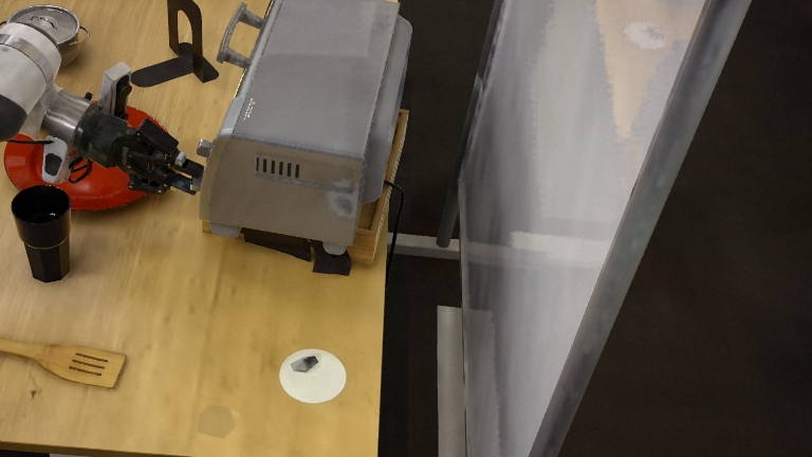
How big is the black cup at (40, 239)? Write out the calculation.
Real size ≈ 14.1 cm
Edge pixels: (40, 185), (40, 281)
Size in pixels = 281 - 185 = 96 px
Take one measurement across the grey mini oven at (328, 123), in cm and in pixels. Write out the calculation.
Real size ≈ 23.0 cm
Edge pixels: (230, 103), (393, 136)
Size in pixels = √((393 - 230)² + (136 - 103)²) = 166 px
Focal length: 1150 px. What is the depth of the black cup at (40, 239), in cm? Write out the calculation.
Depth = focal length × real size / size in pixels = 1150 × 14.1 / 96 = 168.9 cm
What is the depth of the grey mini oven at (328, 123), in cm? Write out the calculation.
Depth = focal length × real size / size in pixels = 1150 × 23.0 / 166 = 159.3 cm
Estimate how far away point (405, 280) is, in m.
2.703
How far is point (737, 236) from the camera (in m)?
2.980
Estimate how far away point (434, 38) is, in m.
3.422
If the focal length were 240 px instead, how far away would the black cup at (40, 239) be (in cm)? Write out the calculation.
Depth = focal length × real size / size in pixels = 240 × 14.1 / 96 = 35.2 cm
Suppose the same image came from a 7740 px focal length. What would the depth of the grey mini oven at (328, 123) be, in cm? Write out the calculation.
Depth = focal length × real size / size in pixels = 7740 × 23.0 / 166 = 1072.4 cm
